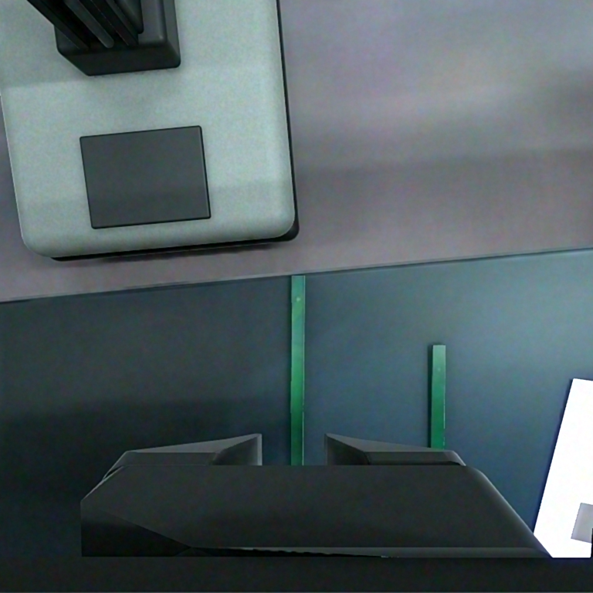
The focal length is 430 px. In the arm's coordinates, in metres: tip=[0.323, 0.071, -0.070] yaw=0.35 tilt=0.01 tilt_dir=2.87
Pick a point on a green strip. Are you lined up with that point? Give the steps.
Green strip: pixel (299, 298)
Spot straight below the gripper: (293, 432)
Error right in the picture ≈ 0.002 m
Error up in the picture ≈ 0.055 m
Picture right, in the arm's axes = (cos(yaw), sin(yaw)) = (cos(0.35), sin(0.35)) = (0.939, 0.343)
Picture up, in the arm's axes = (-sin(yaw), cos(yaw)) = (-0.343, 0.939)
Move = error right × picture right + error up × picture up = 0.002 × (0.939, 0.343) + 0.055 × (-0.343, 0.939) = (-0.017, 0.052) m
New position = tip + move = (0.323, 0.071) + (-0.017, 0.052) = (0.306, 0.123) m
Length of the move = √((-0.017)² + 0.052²) = 0.055 m
Lined up (within 0.02 m)? 0.055 ≥ 0.02, so no
